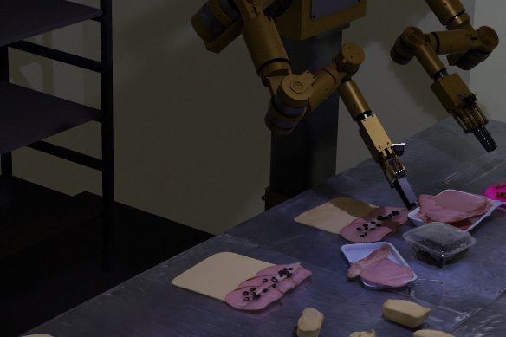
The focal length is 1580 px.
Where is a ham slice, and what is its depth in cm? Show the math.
Position in the image: (440, 213)
Endpoints: (424, 215), (474, 215)
Size in the image = 474 - 424 = 50 px
Physical size: about 12.4 cm
Depth = focal length * physical size / size in the image = 1580 * 12.4 / 50 = 391.8 cm
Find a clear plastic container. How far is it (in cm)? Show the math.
Position in the image: (450, 249)
Endpoints: (406, 232), (466, 256)
Size in the image = sqrt((466 - 406)^2 + (256 - 232)^2) = 65 px
Physical size: about 15.4 cm
Depth = focal length * physical size / size in the image = 1580 * 15.4 / 65 = 374.3 cm
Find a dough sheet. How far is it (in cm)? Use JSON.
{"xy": [212, 276], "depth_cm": 361.0}
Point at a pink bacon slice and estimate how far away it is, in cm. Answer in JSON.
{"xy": [370, 258], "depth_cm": 373.3}
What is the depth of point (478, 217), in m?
3.984
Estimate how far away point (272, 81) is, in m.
3.679
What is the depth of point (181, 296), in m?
3.519
